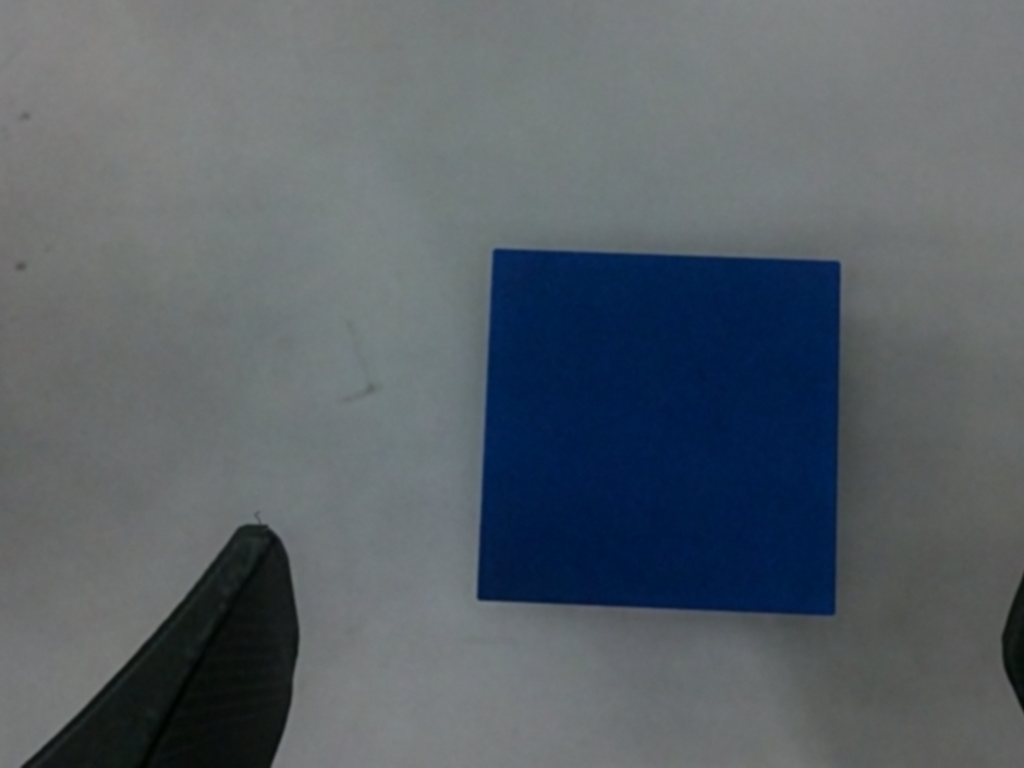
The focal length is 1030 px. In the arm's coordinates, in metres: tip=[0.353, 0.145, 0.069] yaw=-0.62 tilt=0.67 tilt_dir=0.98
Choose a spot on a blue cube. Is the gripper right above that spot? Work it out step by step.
Blue cube: at (647, 389)
Spot straight below the gripper: (648, 583)
Offset right in the image ≈ -0.001 m
Offset up in the image ≈ 0.027 m
Image right, in the arm's axes = (cos(yaw), sin(yaw)) = (cos(-0.62), sin(-0.62)) = (0.814, -0.581)
Image up, in the arm's axes = (-sin(yaw), cos(yaw)) = (0.581, 0.814)
Move = offset right × image right + offset up × image up = -0.001 × (0.814, -0.581) + 0.027 × (0.581, 0.814) = (0.015, 0.023) m
Target = tip + move = (0.353, 0.145) + (0.015, 0.023) = (0.368, 0.168) m
Distance to move = √(0.015² + 0.023²) = 0.027 m
Lined up (within 0.02 m)? 0.027 ≥ 0.02, so no
